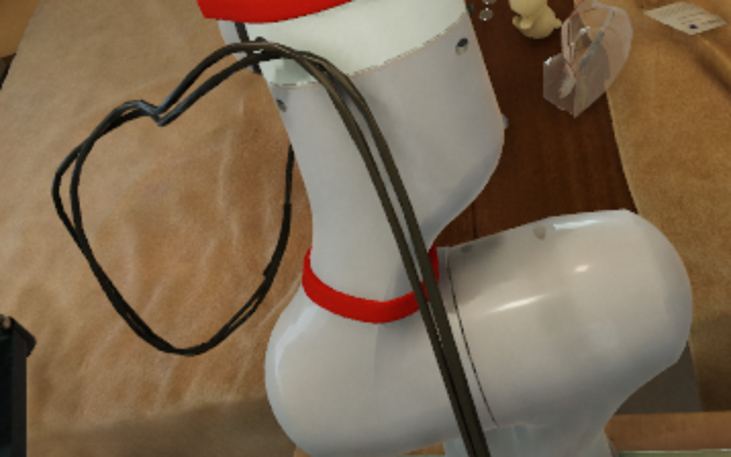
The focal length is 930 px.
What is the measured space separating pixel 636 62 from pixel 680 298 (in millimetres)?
672

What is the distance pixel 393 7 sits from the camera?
0.415 metres

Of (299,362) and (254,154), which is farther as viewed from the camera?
(254,154)

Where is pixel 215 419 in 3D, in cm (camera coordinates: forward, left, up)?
(104.2, 16.1, -20.5)

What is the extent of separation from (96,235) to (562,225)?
856mm

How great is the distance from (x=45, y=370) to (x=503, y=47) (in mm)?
693

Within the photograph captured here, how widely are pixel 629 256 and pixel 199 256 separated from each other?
2.441 feet

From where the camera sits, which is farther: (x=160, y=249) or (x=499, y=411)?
(x=160, y=249)

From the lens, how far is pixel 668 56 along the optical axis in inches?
42.87

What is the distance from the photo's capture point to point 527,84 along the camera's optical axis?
45.41 inches

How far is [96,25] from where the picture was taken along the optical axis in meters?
1.574

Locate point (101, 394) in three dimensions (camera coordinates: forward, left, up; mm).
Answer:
(1086, 295, -185)

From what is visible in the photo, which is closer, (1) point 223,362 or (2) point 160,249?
(1) point 223,362

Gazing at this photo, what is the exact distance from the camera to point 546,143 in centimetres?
108.4

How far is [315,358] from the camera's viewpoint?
20.47 inches

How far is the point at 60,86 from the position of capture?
4.908 ft

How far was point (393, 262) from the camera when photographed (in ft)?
1.549

